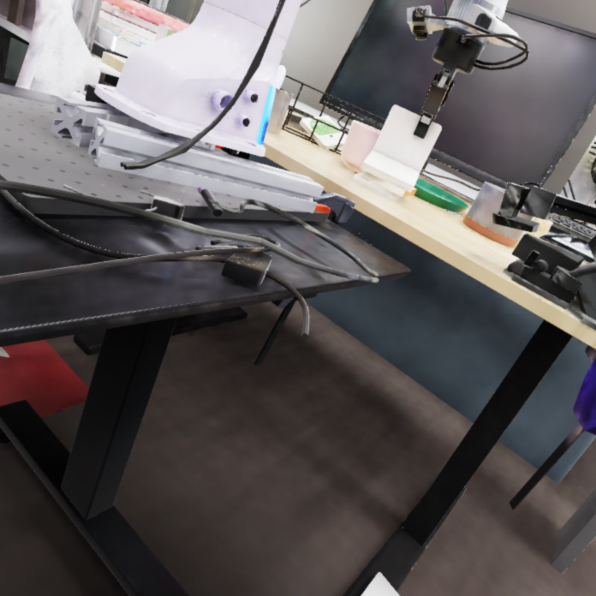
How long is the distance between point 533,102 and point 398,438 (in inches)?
41.54

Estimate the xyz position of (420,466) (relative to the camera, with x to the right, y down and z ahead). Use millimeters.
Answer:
(375, 517, 1541)

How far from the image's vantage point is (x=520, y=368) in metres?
1.030

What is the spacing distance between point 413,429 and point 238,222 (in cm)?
131.1

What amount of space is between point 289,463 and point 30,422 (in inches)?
24.58

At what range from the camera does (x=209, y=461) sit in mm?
1229

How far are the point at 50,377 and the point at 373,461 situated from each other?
90.8 cm

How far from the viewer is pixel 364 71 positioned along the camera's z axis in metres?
1.539

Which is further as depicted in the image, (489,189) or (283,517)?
(283,517)

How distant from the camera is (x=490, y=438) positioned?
1.082 meters

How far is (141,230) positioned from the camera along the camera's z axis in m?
0.468

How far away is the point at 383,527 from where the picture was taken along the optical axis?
1.257 meters

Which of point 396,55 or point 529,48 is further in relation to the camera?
point 396,55

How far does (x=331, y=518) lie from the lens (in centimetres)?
122.0

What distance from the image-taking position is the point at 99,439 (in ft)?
2.746

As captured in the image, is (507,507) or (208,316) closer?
(507,507)

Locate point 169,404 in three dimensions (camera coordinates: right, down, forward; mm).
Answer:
(-343, 284, 1353)

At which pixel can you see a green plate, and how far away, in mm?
[444, 201], 1053 mm
